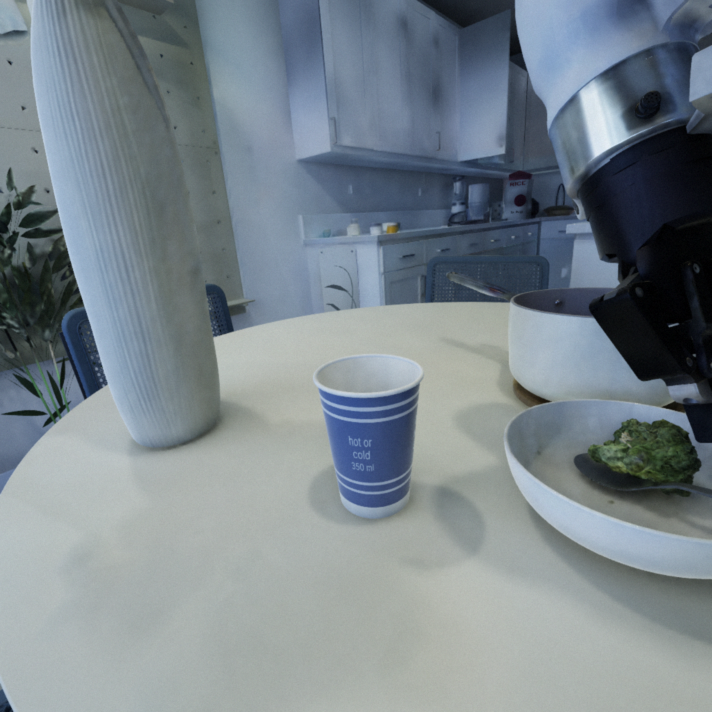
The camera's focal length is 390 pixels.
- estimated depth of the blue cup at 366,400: 0.268 m
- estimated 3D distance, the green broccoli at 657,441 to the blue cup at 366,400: 0.217 m
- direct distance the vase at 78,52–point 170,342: 0.245 m
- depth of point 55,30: 0.310 m
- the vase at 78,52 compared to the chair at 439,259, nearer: the vase
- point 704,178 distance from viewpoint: 0.221 m
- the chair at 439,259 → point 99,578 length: 1.500 m
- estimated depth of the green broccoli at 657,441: 0.288 m
